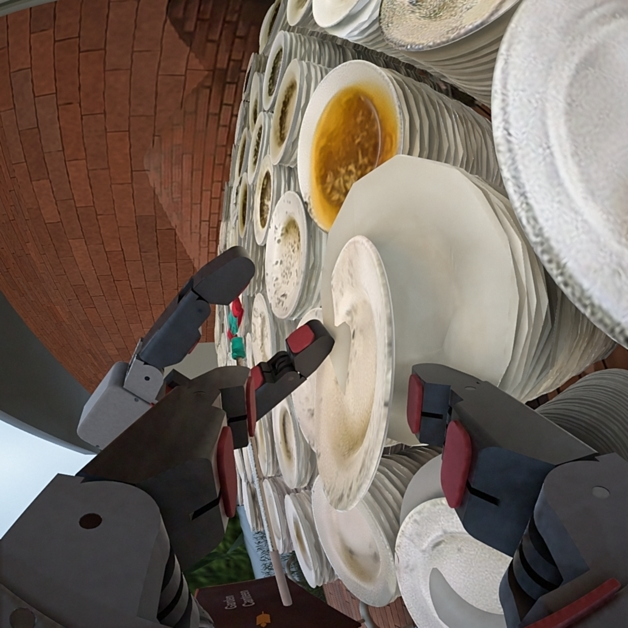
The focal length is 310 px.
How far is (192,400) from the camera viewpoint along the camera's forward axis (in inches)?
5.05

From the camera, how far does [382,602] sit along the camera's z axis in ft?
0.89

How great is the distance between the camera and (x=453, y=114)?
28.1cm

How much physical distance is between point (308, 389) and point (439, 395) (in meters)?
0.39

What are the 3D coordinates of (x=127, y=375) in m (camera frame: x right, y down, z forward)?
(-0.197, 0.065, 0.278)

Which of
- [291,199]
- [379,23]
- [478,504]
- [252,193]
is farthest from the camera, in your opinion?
[252,193]

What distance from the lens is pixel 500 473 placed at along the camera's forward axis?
0.08 meters

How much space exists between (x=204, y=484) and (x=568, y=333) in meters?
0.26

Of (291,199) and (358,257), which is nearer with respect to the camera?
(358,257)

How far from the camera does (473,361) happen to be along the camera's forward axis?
0.17 metres

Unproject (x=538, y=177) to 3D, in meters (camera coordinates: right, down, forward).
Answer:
(0.129, -0.079, 0.131)

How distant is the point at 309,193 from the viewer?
43.6cm

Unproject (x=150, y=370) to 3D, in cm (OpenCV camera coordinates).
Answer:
(-16.1, 5.5, 27.0)

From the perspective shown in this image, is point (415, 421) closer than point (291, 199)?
Yes

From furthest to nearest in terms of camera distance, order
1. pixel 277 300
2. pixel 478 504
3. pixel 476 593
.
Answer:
1. pixel 277 300
2. pixel 476 593
3. pixel 478 504

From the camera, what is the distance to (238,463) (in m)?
1.49

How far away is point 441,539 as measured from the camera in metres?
0.23

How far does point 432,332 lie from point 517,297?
89 mm

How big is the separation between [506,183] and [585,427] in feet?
0.81

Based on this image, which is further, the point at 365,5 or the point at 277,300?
the point at 277,300

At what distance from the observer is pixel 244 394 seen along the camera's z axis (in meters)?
0.16

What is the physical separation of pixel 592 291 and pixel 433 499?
0.22m

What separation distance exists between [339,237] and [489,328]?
0.19m
